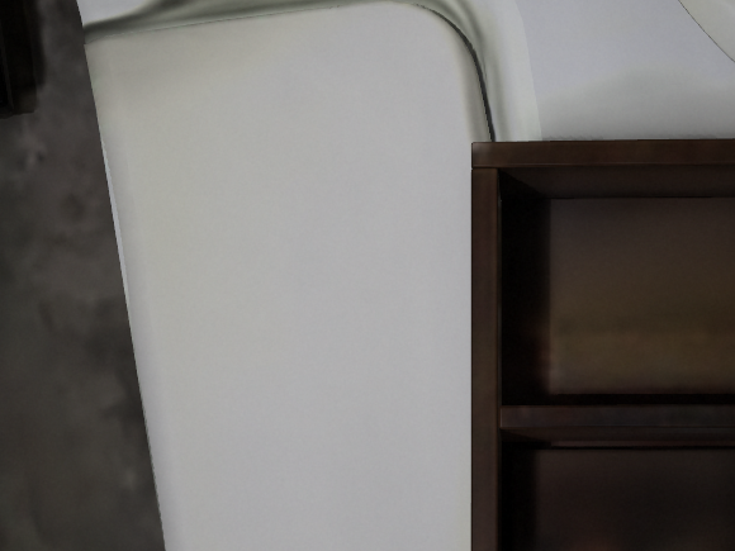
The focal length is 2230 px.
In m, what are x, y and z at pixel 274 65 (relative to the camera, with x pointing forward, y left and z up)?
(0.683, 0.029, 0.064)

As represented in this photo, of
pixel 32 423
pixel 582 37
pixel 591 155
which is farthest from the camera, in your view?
pixel 32 423

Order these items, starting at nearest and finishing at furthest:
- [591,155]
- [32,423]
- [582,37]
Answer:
[591,155] < [582,37] < [32,423]

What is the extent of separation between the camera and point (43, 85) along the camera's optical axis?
1565 mm

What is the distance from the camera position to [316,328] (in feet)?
2.194

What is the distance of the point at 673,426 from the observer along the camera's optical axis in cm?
56.5

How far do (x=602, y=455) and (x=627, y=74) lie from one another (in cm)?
10.9

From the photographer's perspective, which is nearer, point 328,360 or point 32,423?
point 328,360

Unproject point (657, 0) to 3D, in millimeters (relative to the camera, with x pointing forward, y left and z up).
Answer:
(629, -82, 78)

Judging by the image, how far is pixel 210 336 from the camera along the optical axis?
0.690 meters

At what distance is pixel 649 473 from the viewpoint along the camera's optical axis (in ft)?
1.953

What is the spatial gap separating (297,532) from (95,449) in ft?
2.864

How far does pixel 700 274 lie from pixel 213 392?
162 mm

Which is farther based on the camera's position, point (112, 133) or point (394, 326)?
point (112, 133)

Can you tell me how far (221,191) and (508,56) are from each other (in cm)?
10.7

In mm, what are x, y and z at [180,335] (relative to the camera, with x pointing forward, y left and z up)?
(696, 58, -19)

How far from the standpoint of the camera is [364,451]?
2.151 feet

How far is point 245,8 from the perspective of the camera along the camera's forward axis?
0.696 meters

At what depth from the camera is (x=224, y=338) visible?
0.687 metres

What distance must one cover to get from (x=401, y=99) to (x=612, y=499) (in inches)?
5.43

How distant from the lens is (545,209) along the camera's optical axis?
2.033ft

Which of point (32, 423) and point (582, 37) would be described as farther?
point (32, 423)

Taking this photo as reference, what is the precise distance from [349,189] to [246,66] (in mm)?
56
